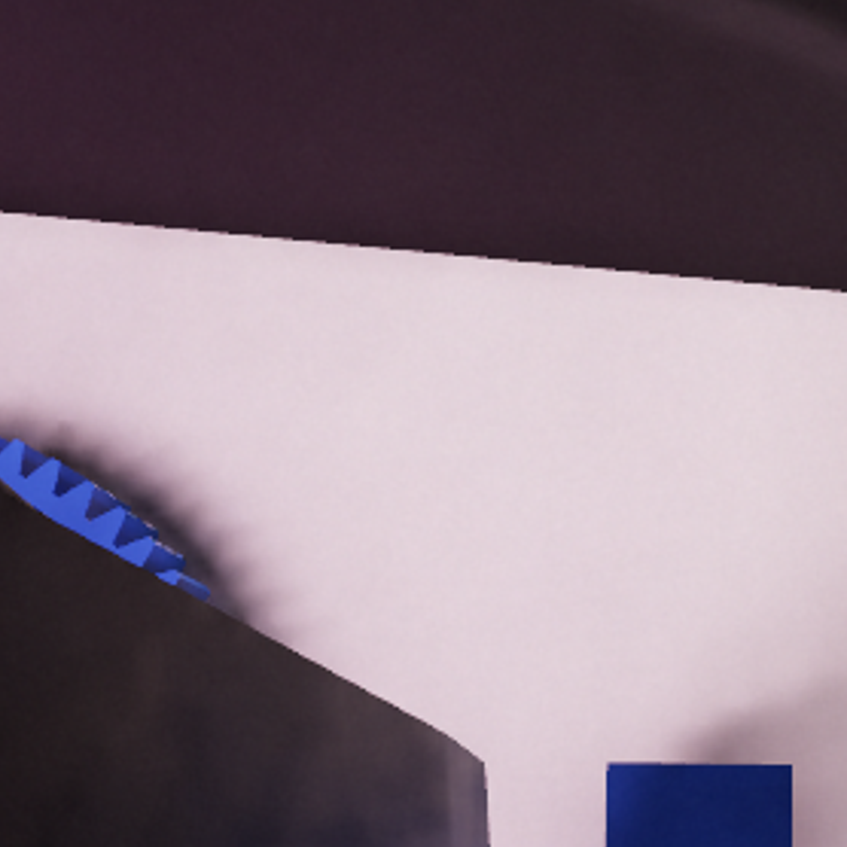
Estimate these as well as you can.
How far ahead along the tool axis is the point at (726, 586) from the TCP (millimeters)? 44 mm
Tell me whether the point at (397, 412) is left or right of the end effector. left
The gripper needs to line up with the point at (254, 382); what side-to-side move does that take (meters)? 0.039 m left
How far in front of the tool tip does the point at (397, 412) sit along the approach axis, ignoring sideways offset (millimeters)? 53 mm
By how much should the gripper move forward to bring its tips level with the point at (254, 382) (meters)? 0.054 m
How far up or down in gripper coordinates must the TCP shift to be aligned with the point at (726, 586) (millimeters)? 12 mm down
